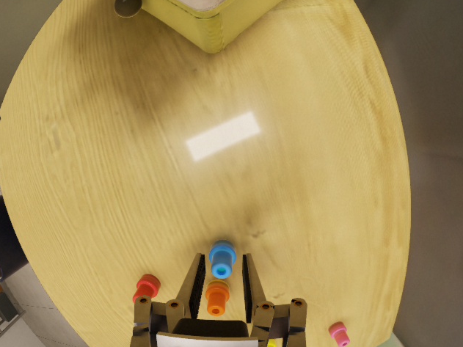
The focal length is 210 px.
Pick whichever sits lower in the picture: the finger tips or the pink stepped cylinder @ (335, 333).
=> the pink stepped cylinder @ (335, 333)
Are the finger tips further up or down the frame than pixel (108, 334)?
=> up
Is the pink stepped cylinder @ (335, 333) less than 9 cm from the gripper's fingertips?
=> no
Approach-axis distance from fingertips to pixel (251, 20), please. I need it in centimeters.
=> 1.7 cm
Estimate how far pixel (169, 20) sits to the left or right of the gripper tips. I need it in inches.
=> left: 2.0 in
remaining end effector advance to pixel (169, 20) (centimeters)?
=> 1.1 cm
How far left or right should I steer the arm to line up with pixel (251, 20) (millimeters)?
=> right: 25 mm
